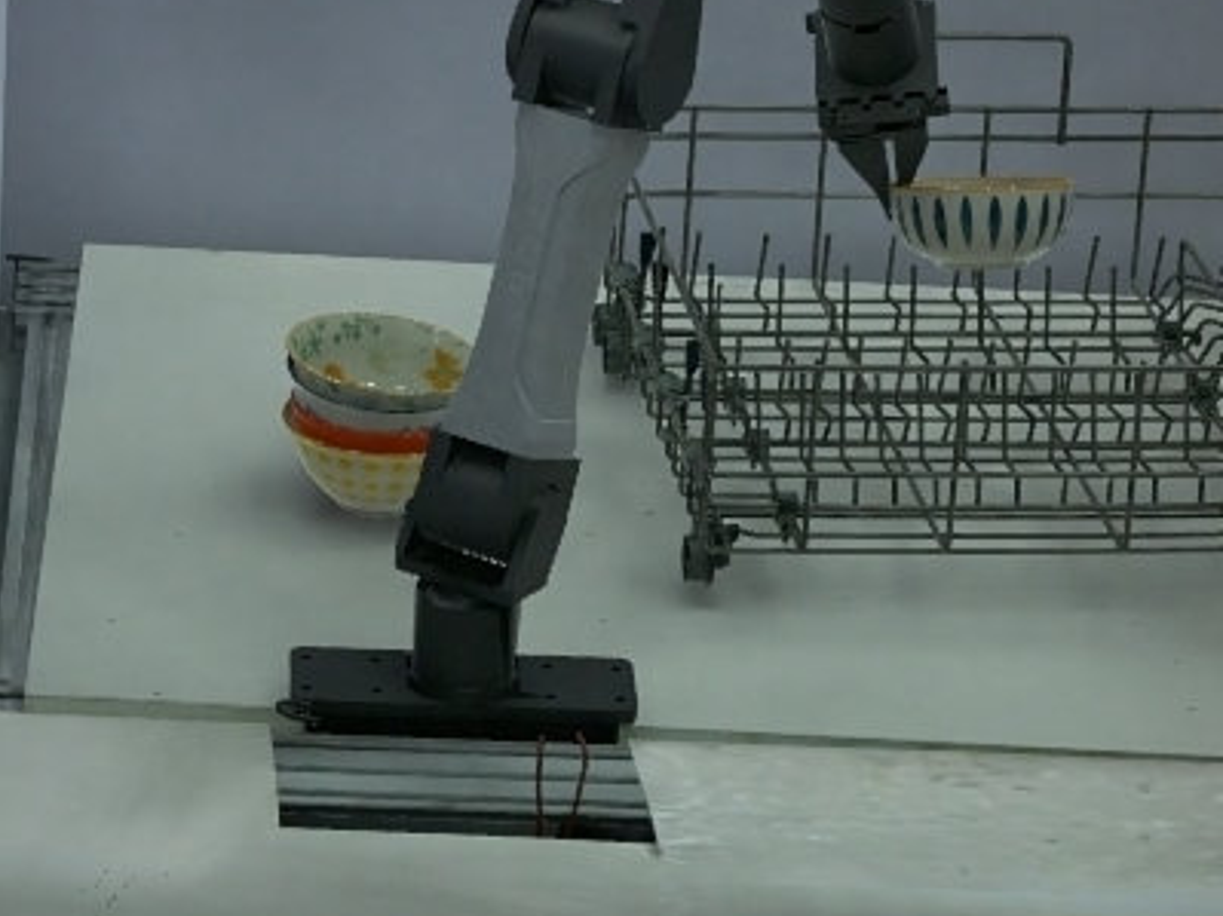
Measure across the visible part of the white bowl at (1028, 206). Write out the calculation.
Actual size ~ 10.5 cm
Opposite edges: (895, 222), (1068, 222)
Size in pixels = 1068 - 895 = 173 px
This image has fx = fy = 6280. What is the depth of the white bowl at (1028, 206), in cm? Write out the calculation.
Depth = focal length * actual size / size in pixels = 6280 * 10.5 / 173 = 381.2 cm
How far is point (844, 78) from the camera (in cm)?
383.0
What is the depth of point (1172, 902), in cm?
344.1
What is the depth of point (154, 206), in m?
4.274
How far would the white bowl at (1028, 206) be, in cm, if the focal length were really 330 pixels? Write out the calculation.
Depth = focal length * actual size / size in pixels = 330 * 10.5 / 173 = 20.0 cm
